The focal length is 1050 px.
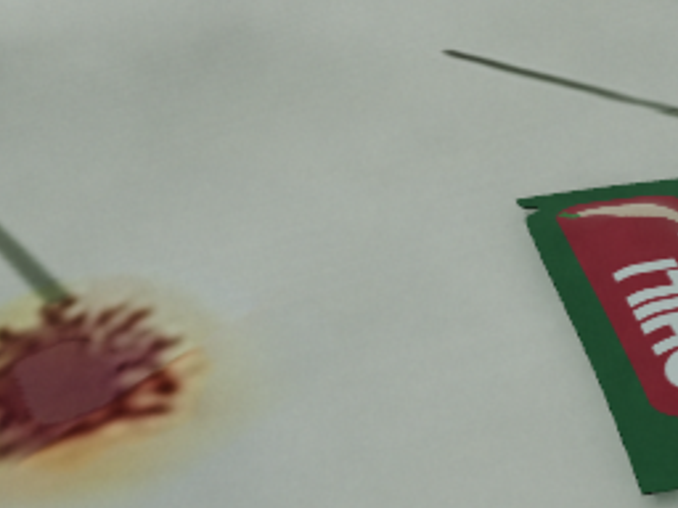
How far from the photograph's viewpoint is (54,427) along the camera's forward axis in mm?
167

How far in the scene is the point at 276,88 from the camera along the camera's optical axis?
27.7 centimetres

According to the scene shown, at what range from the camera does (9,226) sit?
229 millimetres

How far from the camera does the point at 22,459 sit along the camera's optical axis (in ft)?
0.528

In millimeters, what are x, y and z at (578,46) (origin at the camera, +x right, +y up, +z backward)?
(63, 55, -273)

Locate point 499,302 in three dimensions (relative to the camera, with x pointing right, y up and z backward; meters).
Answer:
(0.027, -0.008, -0.178)

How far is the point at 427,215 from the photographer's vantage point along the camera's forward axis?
0.207 m

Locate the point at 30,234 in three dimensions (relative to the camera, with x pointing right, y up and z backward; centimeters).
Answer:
(-6.6, 0.4, -22.4)

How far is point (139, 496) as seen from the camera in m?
0.150

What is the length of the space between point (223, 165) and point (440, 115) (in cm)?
5.3

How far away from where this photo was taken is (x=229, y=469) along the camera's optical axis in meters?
0.152

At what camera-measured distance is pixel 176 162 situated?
0.805 ft

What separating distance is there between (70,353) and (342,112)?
102 mm

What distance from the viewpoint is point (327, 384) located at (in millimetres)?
166
